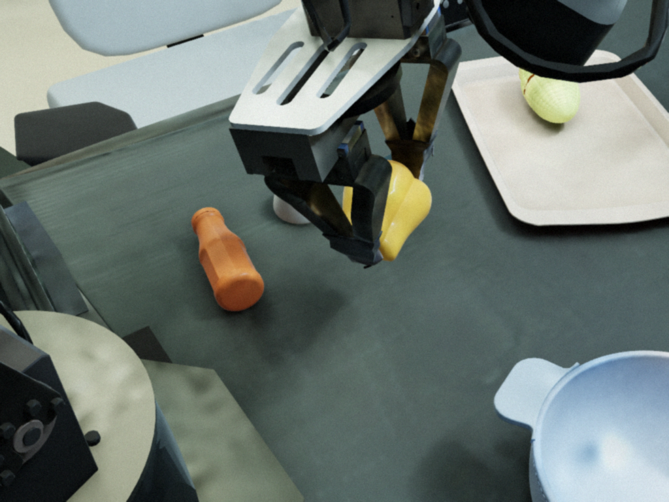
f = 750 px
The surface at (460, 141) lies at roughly 56.8 centimeters from the camera.
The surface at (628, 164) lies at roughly 53.6 centimeters from the camera.
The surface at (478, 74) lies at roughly 62.7 centimeters from the camera.
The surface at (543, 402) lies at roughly 32.5 centimeters from the camera.
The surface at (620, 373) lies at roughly 34.9 centimeters from the camera.
